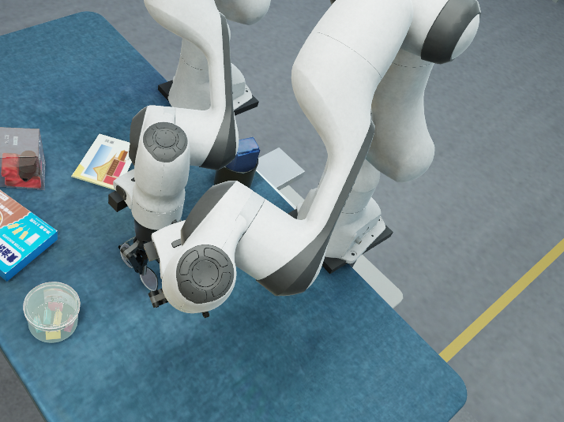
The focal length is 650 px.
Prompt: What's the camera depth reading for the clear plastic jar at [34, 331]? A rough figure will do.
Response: Relative to the camera, the clear plastic jar at [34, 331] sits at a depth of 4 ft.

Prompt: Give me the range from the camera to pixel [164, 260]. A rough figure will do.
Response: The picture puts pixel [164, 260] at a depth of 3 ft.

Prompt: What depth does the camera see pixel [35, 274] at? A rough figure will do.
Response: From the viewpoint of this photo, pixel [35, 274] is 4 ft away.

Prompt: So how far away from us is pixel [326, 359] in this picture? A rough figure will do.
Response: The distance between the camera and pixel [326, 359] comes out to 4 ft.

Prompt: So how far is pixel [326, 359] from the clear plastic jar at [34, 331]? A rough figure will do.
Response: The distance separating pixel [326, 359] and the clear plastic jar at [34, 331] is roughly 2 ft.

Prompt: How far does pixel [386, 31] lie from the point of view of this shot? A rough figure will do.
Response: In this image, the depth of pixel [386, 31] is roughly 3 ft.

